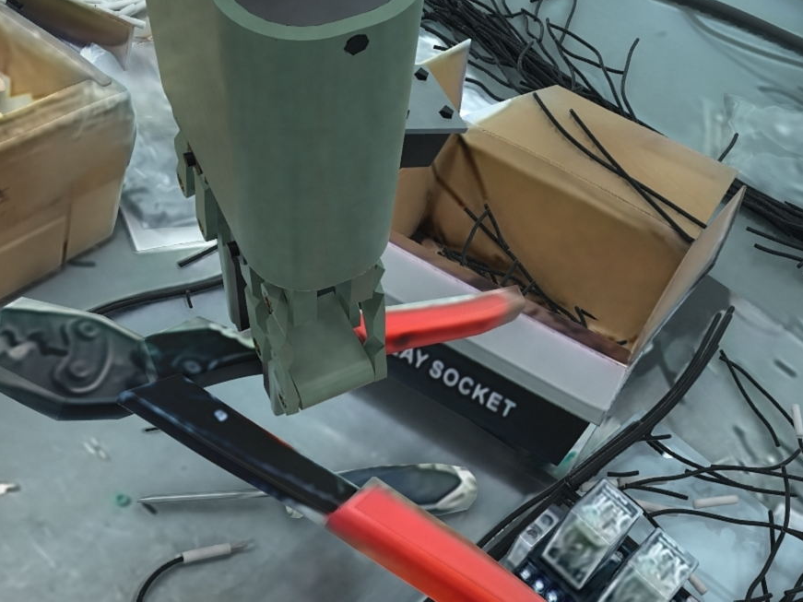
will need to grip the plug-in relay at 602,519, how wide is it
Answer in a sentence. The plug-in relay at 602,519 has a width of 43 millimetres.
